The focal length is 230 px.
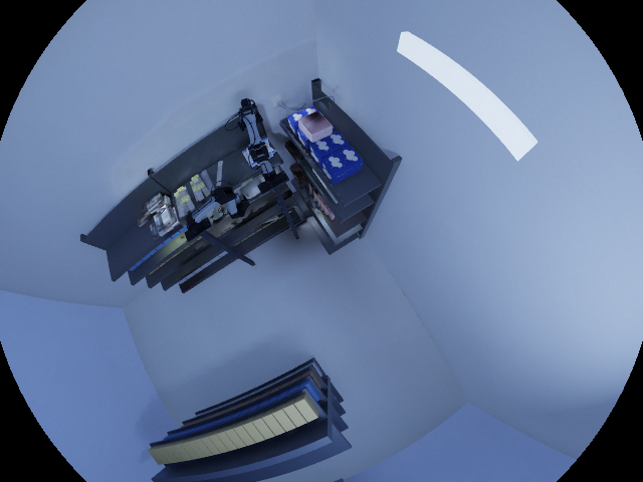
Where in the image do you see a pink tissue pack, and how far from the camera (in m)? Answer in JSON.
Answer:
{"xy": [309, 128], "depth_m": 1.337}

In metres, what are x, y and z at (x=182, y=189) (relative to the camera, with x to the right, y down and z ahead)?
(-1.073, -0.399, 1.538)

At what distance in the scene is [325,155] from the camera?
4.573ft

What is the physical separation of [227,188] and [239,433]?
168.9 cm

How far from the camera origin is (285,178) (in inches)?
59.20

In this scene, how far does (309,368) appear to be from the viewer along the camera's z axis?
6.427 ft

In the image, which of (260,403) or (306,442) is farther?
(260,403)

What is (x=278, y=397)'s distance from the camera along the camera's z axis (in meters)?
1.527

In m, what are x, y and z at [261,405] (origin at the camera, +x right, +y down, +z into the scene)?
(-0.480, 1.319, 1.496)

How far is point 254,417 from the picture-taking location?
1.261 metres

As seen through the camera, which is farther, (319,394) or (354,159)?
(319,394)

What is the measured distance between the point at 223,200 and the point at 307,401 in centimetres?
139.1

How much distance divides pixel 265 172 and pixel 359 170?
60.3 cm

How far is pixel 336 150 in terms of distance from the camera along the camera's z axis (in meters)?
1.406

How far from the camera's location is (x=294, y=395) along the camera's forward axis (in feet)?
4.383

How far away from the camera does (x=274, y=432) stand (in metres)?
1.160

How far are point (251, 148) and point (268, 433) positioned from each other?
1756mm

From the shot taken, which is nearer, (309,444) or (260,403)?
(309,444)
